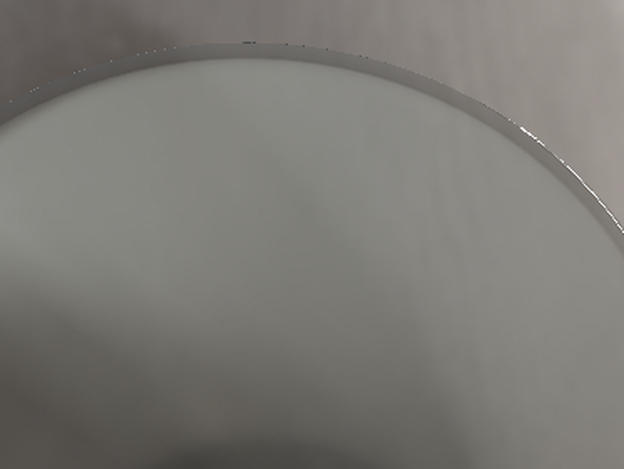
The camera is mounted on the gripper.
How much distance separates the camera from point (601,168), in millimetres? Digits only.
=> 125
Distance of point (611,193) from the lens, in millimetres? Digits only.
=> 126
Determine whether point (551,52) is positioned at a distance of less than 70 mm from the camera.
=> No
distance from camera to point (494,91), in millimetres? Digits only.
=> 130
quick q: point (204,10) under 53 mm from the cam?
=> No
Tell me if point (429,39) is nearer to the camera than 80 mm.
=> No
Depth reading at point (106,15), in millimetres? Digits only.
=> 130
